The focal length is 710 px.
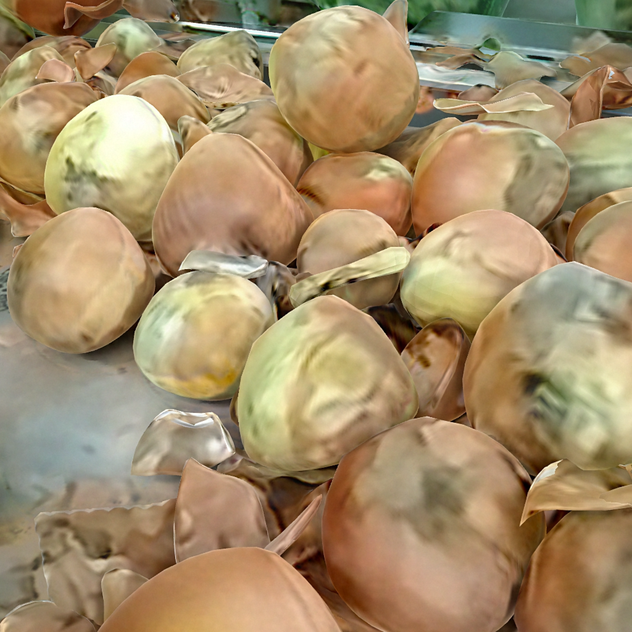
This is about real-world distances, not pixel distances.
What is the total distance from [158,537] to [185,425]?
55mm

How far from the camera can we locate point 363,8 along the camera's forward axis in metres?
0.450

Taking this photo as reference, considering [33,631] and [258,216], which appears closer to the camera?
[33,631]

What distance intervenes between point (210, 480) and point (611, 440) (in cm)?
16.6

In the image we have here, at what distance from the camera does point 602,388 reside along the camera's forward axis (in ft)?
0.870

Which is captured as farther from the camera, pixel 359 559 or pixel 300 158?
pixel 300 158

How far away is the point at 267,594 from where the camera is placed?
204 mm

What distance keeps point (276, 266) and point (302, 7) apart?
1.220ft

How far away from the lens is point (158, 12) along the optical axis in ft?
2.175

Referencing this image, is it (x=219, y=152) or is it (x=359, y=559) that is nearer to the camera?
(x=359, y=559)

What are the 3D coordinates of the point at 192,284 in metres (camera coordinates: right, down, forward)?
(-0.065, -0.016, 0.374)

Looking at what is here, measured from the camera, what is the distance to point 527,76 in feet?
1.802

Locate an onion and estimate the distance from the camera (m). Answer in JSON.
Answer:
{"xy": [335, 400], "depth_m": 0.299}

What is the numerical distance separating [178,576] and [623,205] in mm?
291

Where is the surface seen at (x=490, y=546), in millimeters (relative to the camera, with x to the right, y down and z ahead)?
(61, 81, 248)

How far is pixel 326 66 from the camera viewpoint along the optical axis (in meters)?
0.426

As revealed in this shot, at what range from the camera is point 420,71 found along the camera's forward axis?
0.590 m

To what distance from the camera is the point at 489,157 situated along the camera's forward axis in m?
0.414
